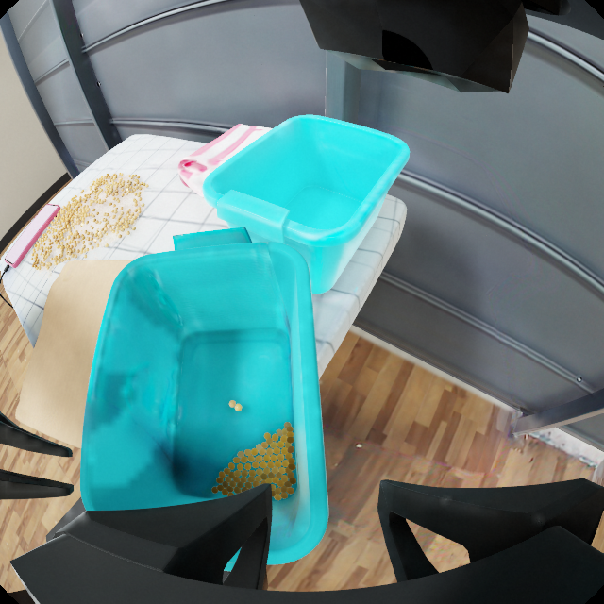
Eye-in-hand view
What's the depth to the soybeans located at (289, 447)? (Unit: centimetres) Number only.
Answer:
20.8
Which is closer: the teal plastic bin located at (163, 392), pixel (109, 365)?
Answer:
pixel (109, 365)
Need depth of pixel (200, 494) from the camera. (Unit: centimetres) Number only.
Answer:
19.1
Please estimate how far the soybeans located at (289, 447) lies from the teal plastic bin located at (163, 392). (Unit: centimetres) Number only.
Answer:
11.5
